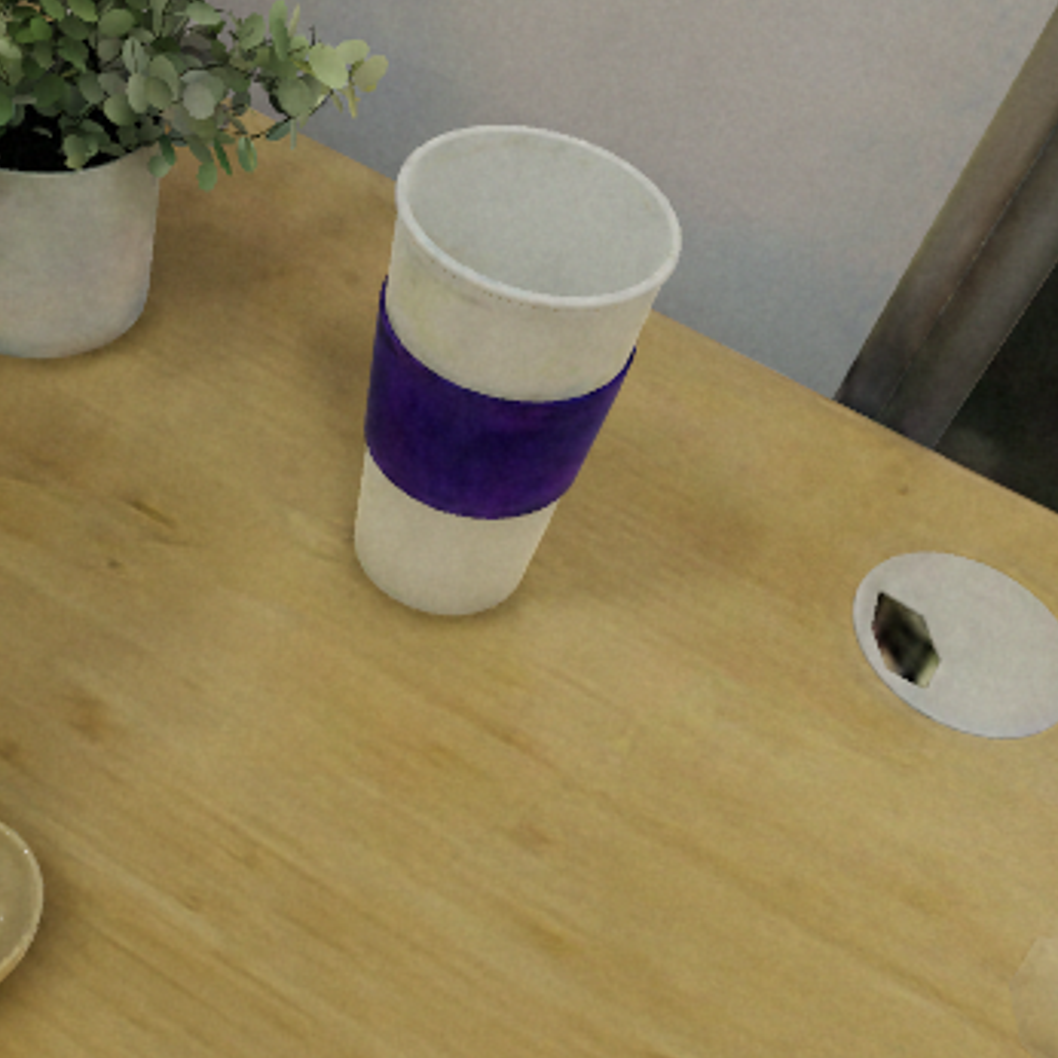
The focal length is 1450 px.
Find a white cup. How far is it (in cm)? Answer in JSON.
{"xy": [457, 530], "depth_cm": 50.5}
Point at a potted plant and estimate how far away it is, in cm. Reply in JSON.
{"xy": [7, 114], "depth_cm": 47.1}
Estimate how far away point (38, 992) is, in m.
0.445
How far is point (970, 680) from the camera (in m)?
0.566
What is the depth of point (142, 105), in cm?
46.9
